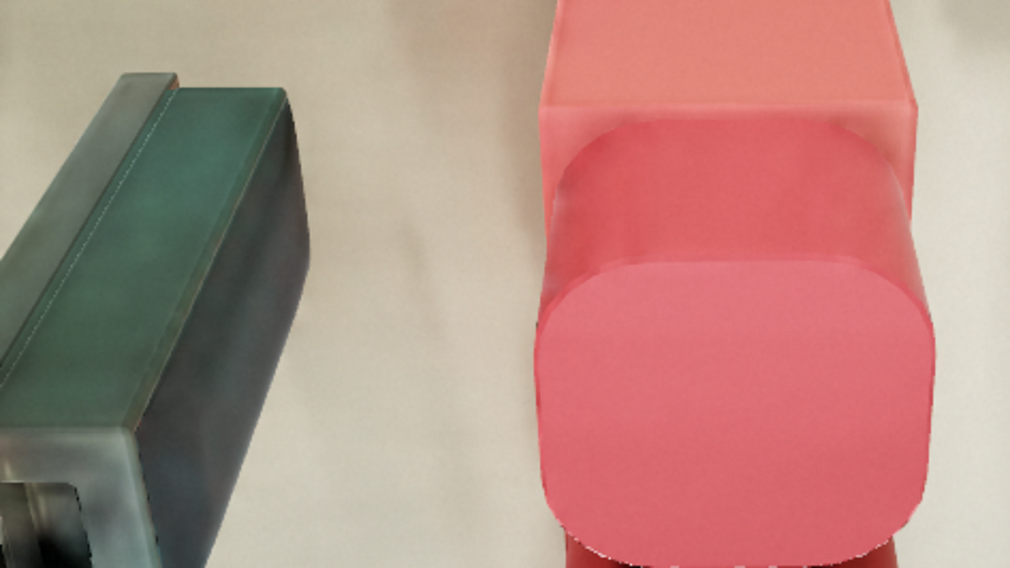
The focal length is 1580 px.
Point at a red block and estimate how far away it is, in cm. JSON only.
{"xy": [754, 182], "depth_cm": 11.9}
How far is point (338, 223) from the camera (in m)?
0.179
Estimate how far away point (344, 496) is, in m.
0.197
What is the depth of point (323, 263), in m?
0.181
